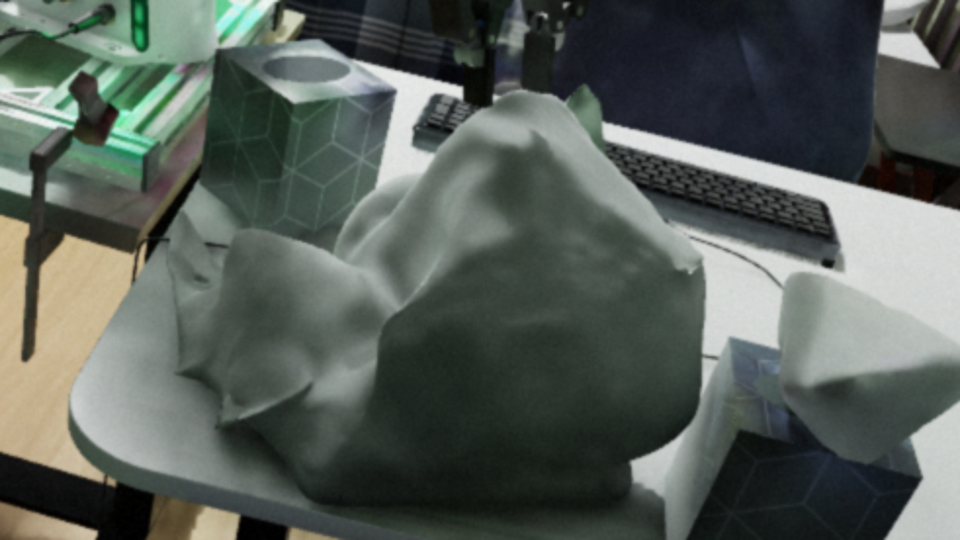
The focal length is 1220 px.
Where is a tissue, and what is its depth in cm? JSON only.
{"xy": [845, 333], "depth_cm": 71.0}
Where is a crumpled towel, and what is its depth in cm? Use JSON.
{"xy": [472, 370], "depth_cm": 77.5}
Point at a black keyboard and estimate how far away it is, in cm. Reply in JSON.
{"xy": [691, 198], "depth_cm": 125.9}
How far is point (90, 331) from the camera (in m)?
2.124
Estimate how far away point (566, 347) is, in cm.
78.6
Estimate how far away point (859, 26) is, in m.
1.625
